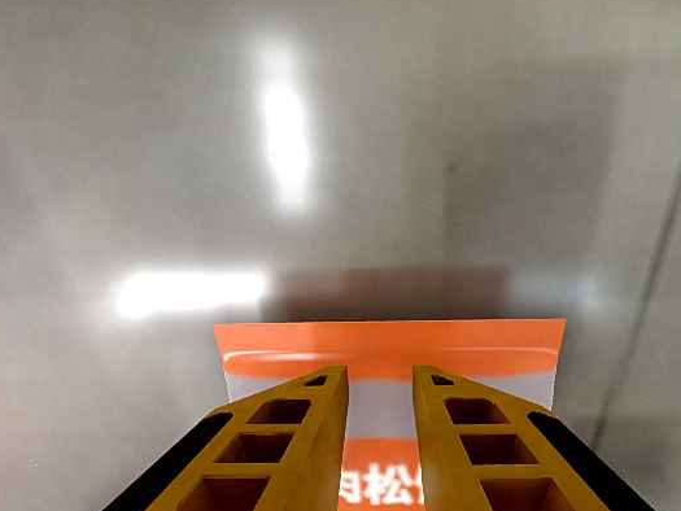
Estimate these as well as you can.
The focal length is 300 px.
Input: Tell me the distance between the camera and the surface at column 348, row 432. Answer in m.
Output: 0.094 m
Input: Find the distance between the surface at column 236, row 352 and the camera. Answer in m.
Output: 0.111 m
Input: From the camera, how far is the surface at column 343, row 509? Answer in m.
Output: 0.098 m
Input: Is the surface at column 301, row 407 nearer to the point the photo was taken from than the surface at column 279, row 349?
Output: yes
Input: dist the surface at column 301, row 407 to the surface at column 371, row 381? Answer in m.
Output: 0.036 m
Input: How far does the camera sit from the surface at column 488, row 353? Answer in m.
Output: 0.095 m
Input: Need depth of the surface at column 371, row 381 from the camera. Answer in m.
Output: 0.099 m
